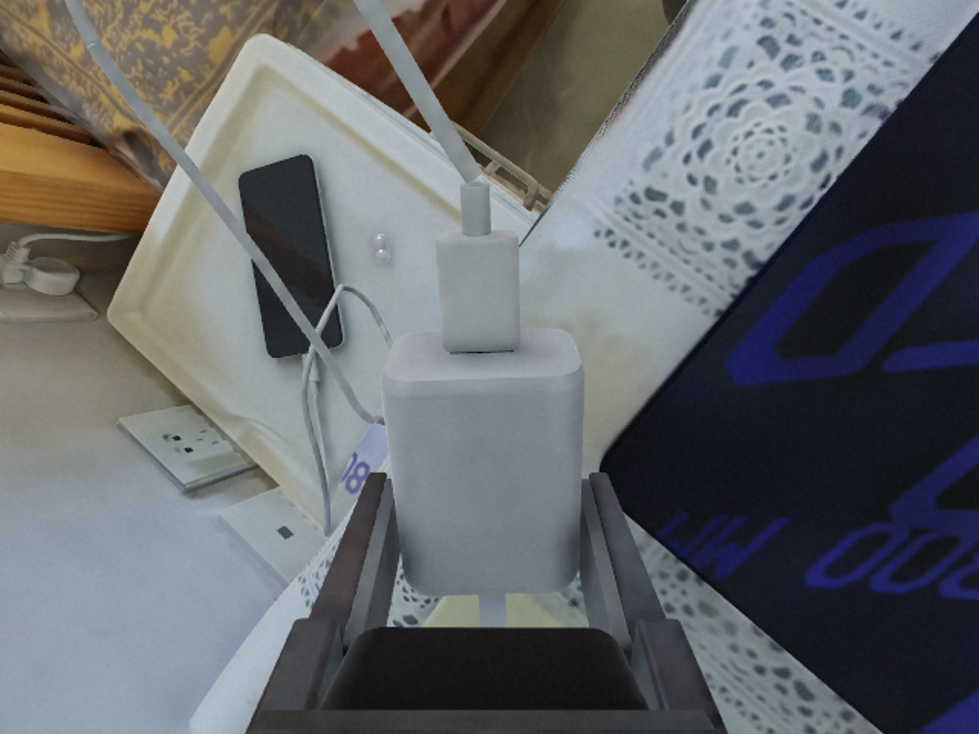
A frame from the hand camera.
Aiming the tool tip at the white charging cable at pixel (193, 170) without moving forward requires 8.6 cm to the left and 7.0 cm up.
The image puts the white charging cable at pixel (193, 170) at a depth of 17.8 cm.
